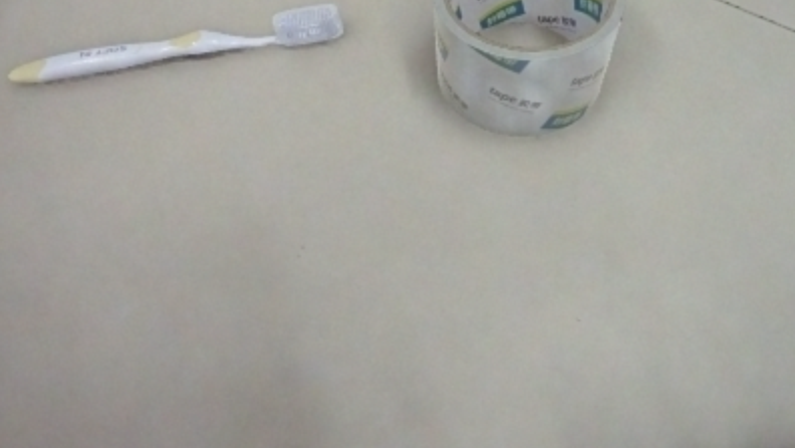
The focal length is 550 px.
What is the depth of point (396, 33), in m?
0.324
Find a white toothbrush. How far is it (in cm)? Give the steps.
Location: (314, 29)
Edge pixels: (8, 74), (340, 19)
Size in pixels = sqrt((340 - 8)**2 + (74 - 19)**2) = 337 px
Actual size ~ 18.8 cm
Distance = focal length * actual size / size in pixels = 550 * 18.8 / 337 = 30.7 cm
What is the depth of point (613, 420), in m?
0.210
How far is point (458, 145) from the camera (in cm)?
28.0
